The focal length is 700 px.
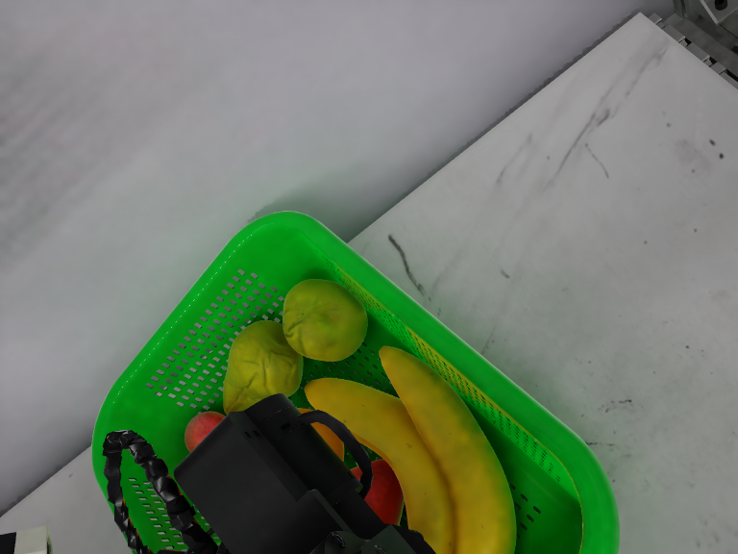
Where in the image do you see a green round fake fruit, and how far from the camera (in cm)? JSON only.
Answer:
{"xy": [335, 331], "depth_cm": 55.2}

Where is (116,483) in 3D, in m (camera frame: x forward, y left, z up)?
(0.330, 0.119, -0.097)

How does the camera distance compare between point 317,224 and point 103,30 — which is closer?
point 103,30

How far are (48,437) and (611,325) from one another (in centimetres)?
57.4

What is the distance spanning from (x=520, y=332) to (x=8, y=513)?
1.906 feet

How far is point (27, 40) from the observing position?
440 millimetres

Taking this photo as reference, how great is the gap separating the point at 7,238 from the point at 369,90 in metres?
0.304

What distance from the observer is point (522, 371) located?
513mm

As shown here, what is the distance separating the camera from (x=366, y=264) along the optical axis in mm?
493

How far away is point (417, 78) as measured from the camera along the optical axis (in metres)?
0.579

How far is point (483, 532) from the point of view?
1.443ft

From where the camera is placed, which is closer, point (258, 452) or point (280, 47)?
point (258, 452)

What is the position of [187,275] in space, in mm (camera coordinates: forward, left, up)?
(641, 165, 1)

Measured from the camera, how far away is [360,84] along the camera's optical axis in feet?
1.841

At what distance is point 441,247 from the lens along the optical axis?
59.3 centimetres

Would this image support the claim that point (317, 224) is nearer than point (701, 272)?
No

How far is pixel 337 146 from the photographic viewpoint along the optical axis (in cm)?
59.9

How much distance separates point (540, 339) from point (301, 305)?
0.603ft
